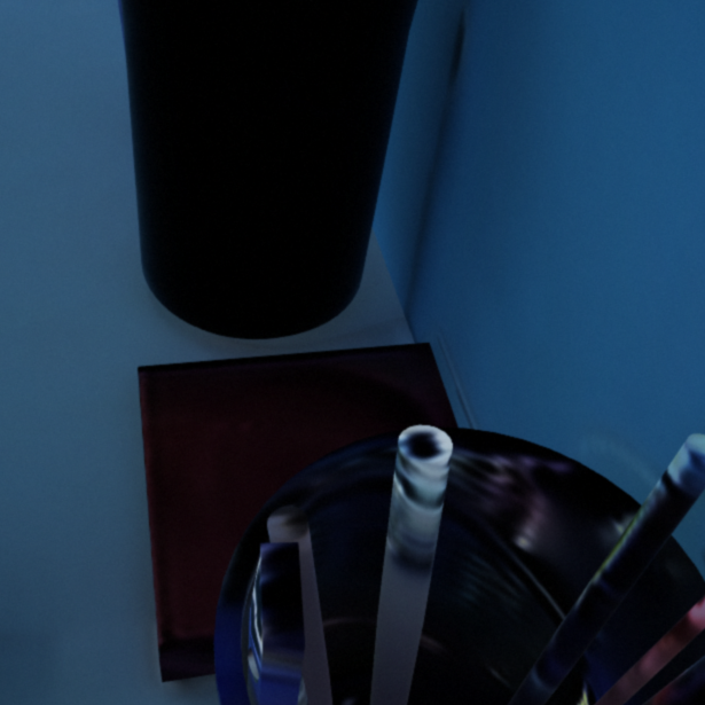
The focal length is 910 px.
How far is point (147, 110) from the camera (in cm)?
28.4
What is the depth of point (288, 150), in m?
0.275
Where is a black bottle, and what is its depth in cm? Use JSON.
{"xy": [292, 2], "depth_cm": 24.1}
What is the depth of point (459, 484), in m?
0.192
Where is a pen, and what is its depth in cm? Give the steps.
Location: (398, 636)
Opposite edges: (380, 587), (428, 593)
Apparent span = √((428 - 380)² + (593 - 587)²) = 48 px
Real span ≈ 1.0 cm
Distance = focal length · real span / apparent span = 910 · 1.0 / 48 = 19.0 cm
